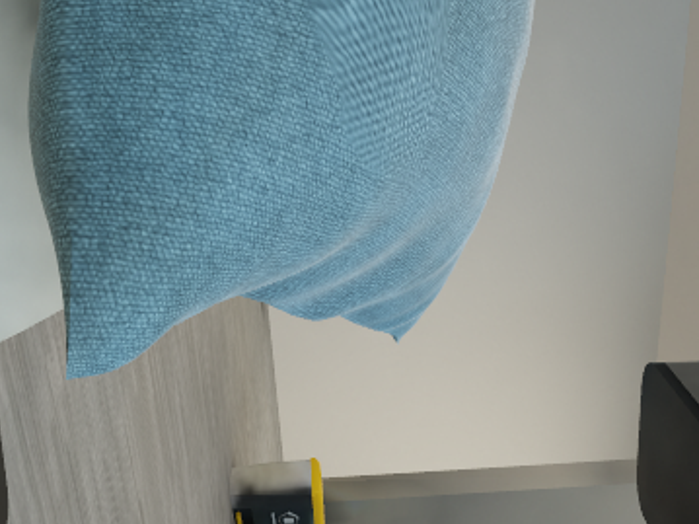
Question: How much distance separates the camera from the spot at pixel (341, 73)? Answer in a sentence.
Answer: It's roughly 0.290m from the lens.

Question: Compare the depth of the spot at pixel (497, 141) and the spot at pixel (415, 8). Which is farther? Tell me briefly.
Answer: The spot at pixel (497, 141).

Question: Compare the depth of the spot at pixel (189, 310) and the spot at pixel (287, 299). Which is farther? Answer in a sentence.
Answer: The spot at pixel (287, 299) sits farther back.

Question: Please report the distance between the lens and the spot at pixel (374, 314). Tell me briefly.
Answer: Looks like 0.539m.

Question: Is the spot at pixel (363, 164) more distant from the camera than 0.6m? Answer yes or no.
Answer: No.

